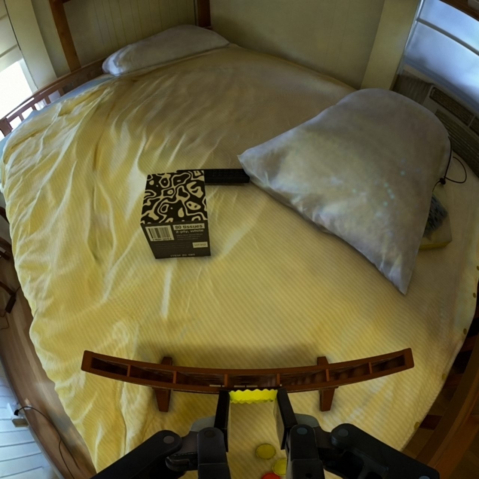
Check the distance from my fingertips to the patterned box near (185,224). I need it in centimetres. Digits only. Answer: 29.6
how much the gripper must go left-right, up-down and front-back for touching the white pillow near (351,159) in centimetres? Answer: right: 20.8, up: 25.8, forward: 27.9
How far sideways must you move the gripper to be aligned with the yellow chip near (264,450) in centimetres? Answer: right: 3.1
Say whether I should move up or down, in my camera's view, to point at the yellow chip near (264,450). Answer: down
